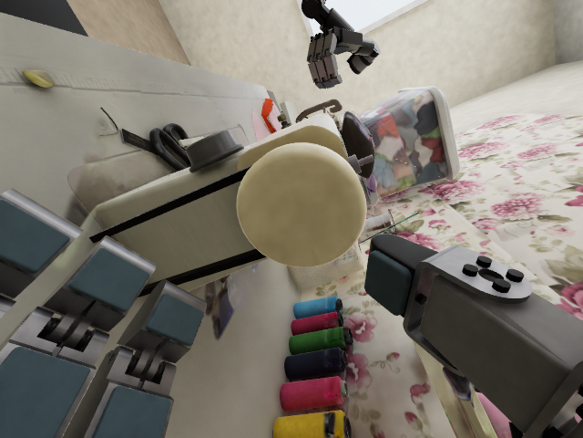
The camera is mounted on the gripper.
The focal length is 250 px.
Query: The pink thread spool at (288, 398) — depth?
Result: 0.391 meters
Query: How far away from the viewer does the dark dial at (199, 154) sit?
Result: 0.192 meters
Query: Say which is more distant from the camera: the hand wheel at (278, 199) or the pale pink fabric at (262, 130).
Result: the pale pink fabric
